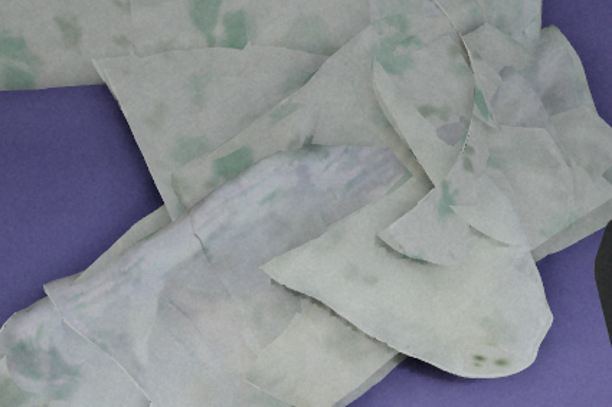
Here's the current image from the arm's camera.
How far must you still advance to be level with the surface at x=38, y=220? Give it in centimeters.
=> 9.5 cm
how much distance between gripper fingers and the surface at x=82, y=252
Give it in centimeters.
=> 13.7 cm
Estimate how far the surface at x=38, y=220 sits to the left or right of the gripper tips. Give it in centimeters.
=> 7.2 cm left
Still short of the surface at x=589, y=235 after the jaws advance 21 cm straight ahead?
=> no
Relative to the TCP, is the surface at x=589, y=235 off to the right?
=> yes
